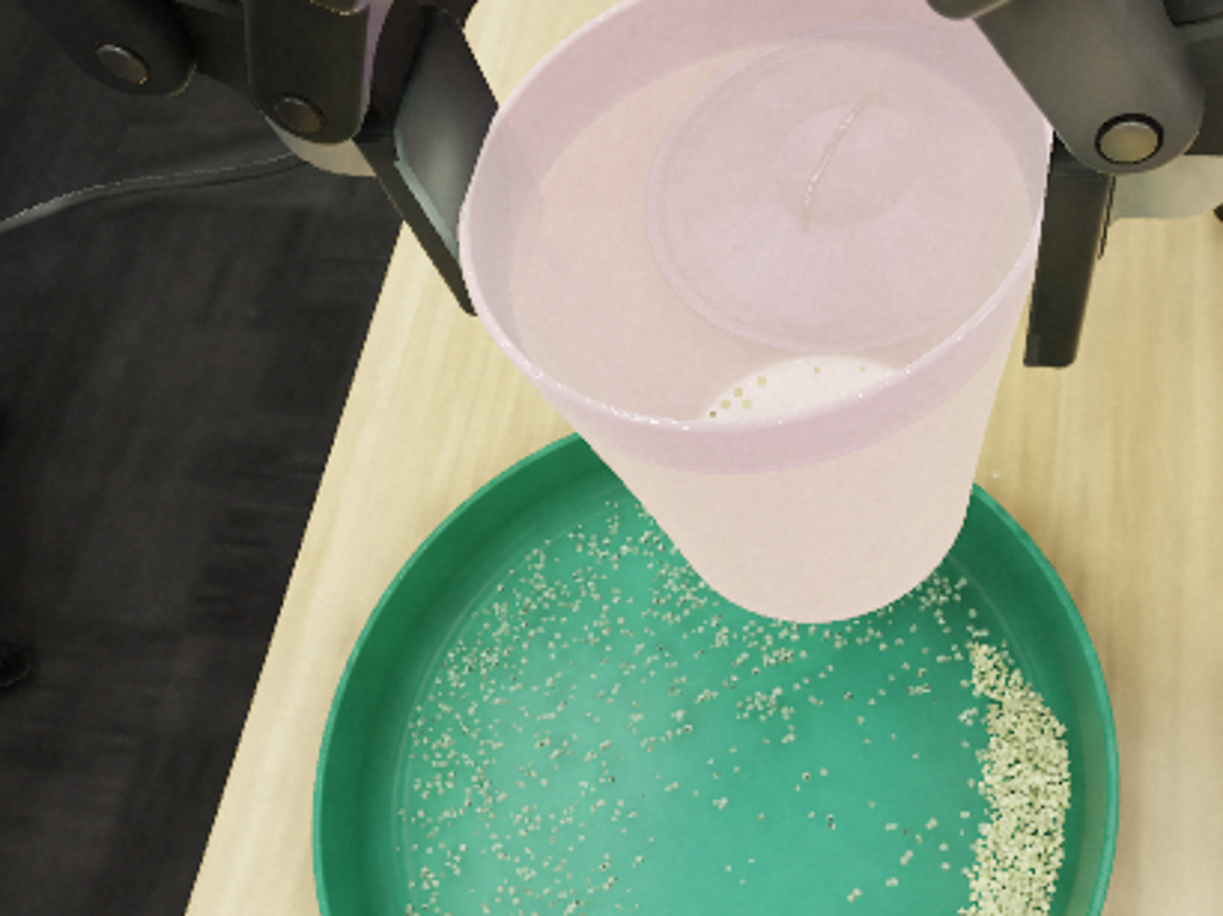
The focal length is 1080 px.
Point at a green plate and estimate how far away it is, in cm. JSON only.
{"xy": [878, 827], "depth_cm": 25.2}
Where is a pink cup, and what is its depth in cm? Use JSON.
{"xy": [759, 138], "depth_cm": 17.3}
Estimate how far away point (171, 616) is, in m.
1.272
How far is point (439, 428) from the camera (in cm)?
31.9
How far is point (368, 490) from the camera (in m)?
0.316
